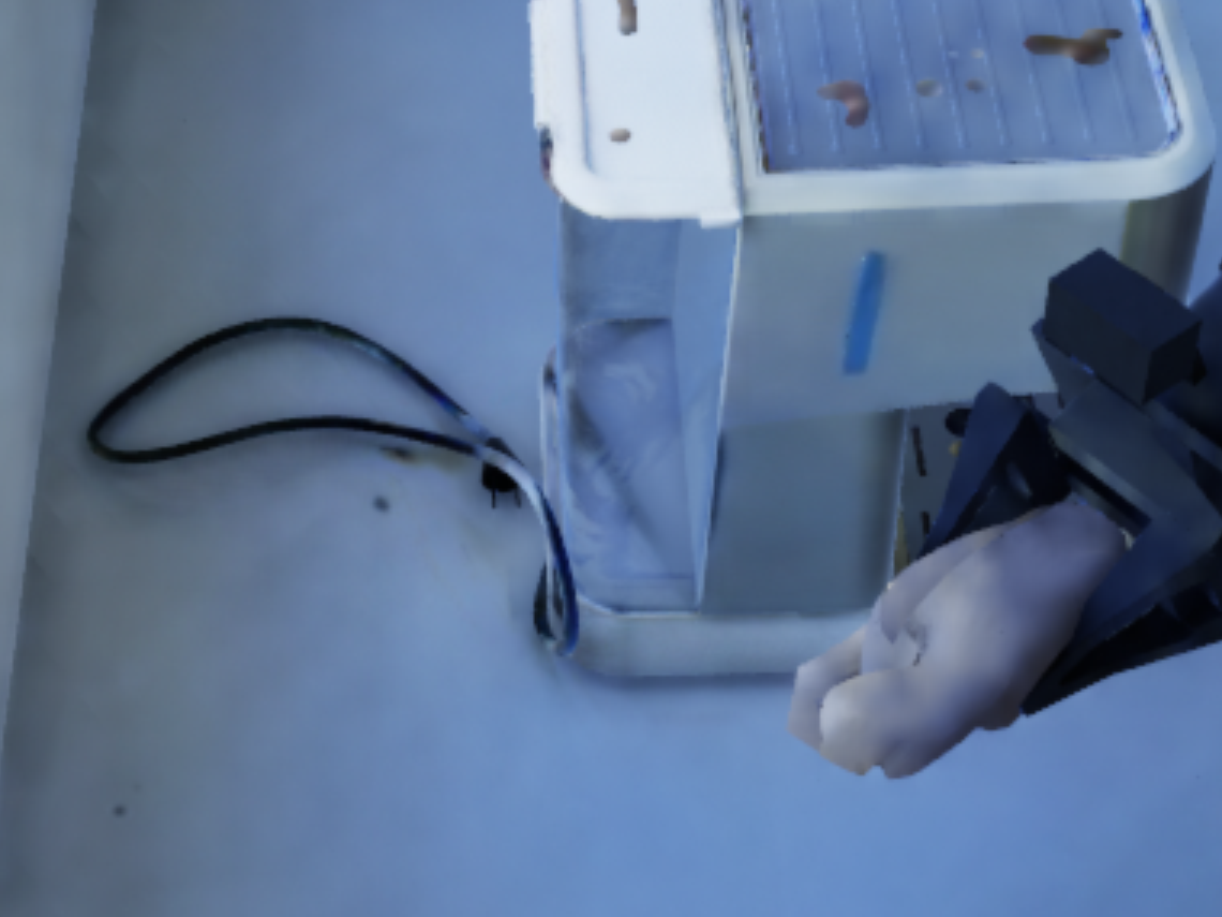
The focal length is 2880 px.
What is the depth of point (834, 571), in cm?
122.7
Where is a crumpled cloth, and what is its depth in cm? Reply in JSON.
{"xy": [895, 715], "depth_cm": 88.8}
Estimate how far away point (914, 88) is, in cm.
111.5
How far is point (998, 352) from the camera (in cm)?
112.8
